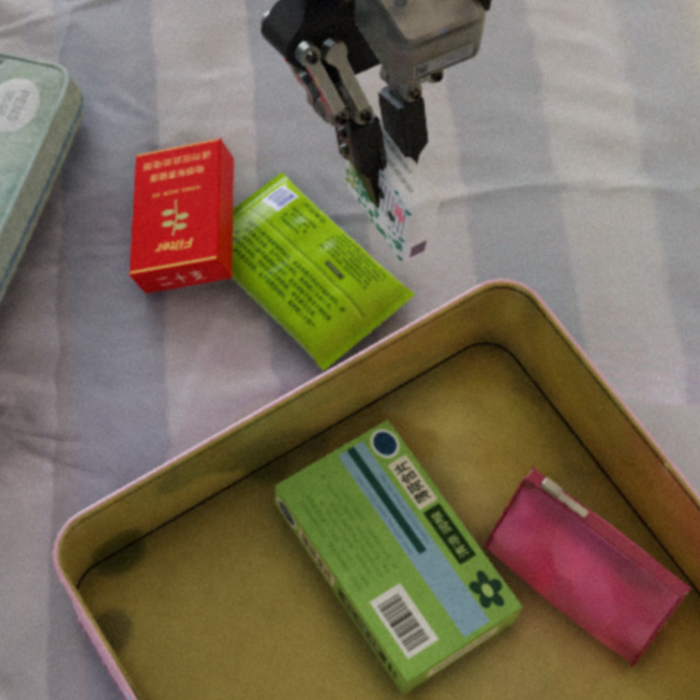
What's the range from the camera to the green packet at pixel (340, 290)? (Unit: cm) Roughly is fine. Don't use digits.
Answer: eighty-two centimetres
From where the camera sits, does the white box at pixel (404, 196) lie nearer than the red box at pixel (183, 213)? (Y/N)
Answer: Y
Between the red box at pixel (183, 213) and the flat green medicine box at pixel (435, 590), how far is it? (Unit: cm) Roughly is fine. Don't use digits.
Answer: twenty-five centimetres
